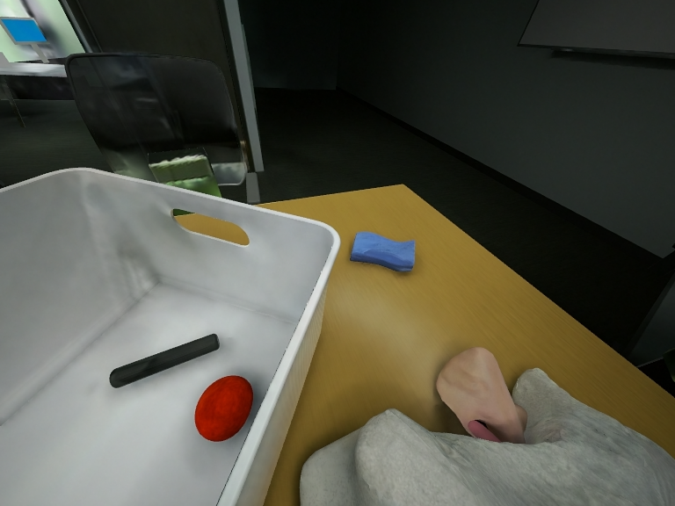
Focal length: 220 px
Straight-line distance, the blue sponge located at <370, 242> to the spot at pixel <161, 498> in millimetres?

370 millimetres

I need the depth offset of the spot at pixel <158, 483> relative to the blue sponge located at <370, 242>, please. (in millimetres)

-219 millimetres

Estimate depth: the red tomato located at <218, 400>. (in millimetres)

189 millimetres

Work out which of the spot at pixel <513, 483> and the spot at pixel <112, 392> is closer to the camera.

The spot at pixel <513, 483>

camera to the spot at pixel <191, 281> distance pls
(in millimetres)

307 millimetres

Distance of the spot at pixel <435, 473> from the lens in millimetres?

138 millimetres

